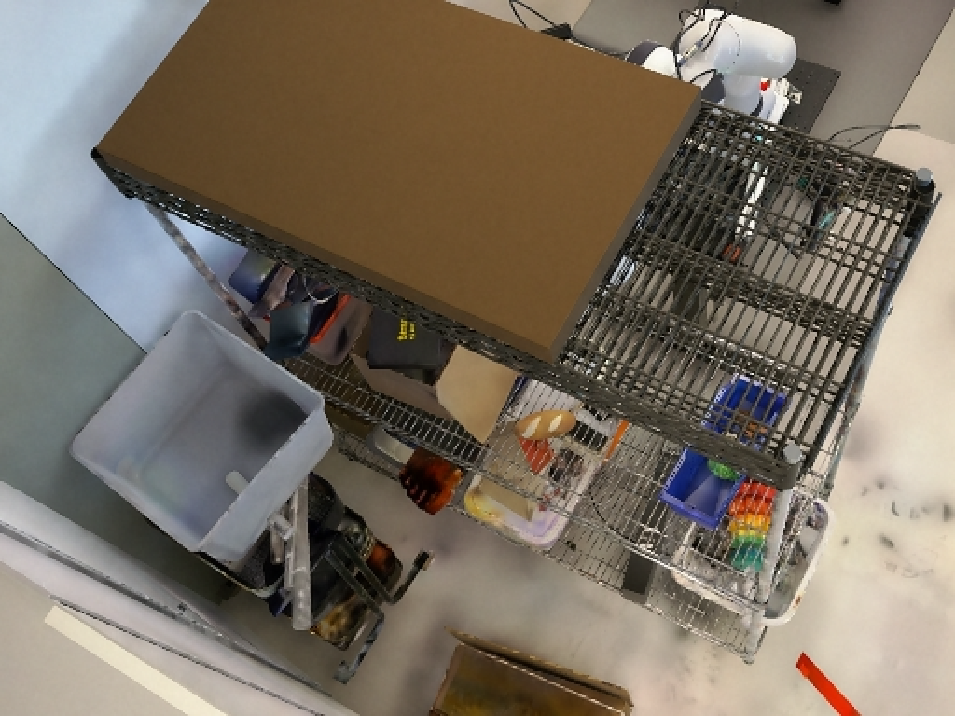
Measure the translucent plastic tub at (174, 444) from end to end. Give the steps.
Real size ≈ 45.0 cm
Opposite edges: (130, 373), (288, 499)
Apparent size = √((288 − 130)² + (499 − 373)²) = 202 px
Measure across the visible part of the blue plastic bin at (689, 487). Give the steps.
Real size ≈ 13.9 cm
Opposite edges: (671, 471), (730, 505)
Apparent size = √((730 − 671)² + (505 − 471)²) = 68 px
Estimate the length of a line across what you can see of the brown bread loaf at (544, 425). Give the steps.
Real size ≈ 13.6 cm
Opposite edges: (514, 425), (574, 425)
Apparent size = 574 − 514 = 60 px
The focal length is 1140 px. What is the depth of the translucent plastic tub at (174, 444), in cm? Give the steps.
Distance = focal length × real size ÷ apparent size = 1140 × 45.0 ÷ 202 = 254.0 cm
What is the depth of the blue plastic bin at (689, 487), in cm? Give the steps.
Distance = focal length × real size ÷ apparent size = 1140 × 13.9 ÷ 68 = 233.0 cm
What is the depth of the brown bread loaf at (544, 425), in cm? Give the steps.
Distance = focal length × real size ÷ apparent size = 1140 × 13.6 ÷ 60 = 258.4 cm
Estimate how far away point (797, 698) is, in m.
2.998
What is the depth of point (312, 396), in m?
2.487
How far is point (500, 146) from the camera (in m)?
1.856
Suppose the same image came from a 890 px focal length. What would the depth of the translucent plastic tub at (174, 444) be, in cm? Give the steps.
Distance = focal length × real size ÷ apparent size = 890 × 45.0 ÷ 202 = 198.3 cm
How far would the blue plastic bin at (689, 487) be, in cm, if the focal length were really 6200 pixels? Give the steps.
Distance = focal length × real size ÷ apparent size = 6200 × 13.9 ÷ 68 = 1267.4 cm
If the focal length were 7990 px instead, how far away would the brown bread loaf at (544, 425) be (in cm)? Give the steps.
Distance = focal length × real size ÷ apparent size = 7990 × 13.6 ÷ 60 = 1811.1 cm
